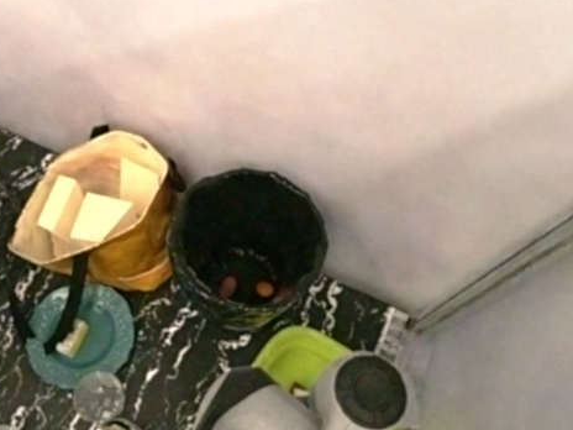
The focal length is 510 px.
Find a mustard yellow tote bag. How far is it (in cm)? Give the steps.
Pixel: (119, 226)
Edges: (39, 182), (131, 290)
Size in pixels = √((131 - 39)² + (290 - 182)²) = 142 px
Physical size ≈ 27.3 cm
Distance = focal length · physical size / size in pixels = 510 · 27.3 / 142 = 98.0 cm
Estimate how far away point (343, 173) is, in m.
0.802
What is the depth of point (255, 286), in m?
1.060
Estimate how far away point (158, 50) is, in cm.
73.8
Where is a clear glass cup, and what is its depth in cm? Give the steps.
Pixel: (98, 397)
Edges: (72, 397), (124, 397)
Size in pixels = 124 - 72 = 52 px
Physical size ≈ 9.0 cm
Distance = focal length · physical size / size in pixels = 510 · 9.0 / 52 = 88.3 cm
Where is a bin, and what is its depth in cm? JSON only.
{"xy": [220, 215], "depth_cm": 94.7}
